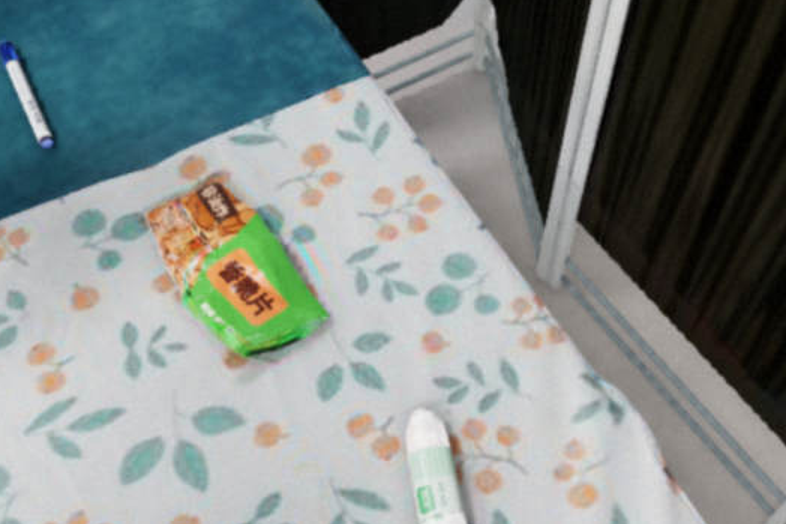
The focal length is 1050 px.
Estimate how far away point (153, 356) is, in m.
0.94
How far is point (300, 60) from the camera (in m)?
1.14
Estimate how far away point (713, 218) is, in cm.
127.9
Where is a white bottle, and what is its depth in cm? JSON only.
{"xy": [435, 479], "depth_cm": 85.6}
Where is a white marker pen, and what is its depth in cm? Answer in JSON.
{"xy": [18, 72], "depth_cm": 109.2}
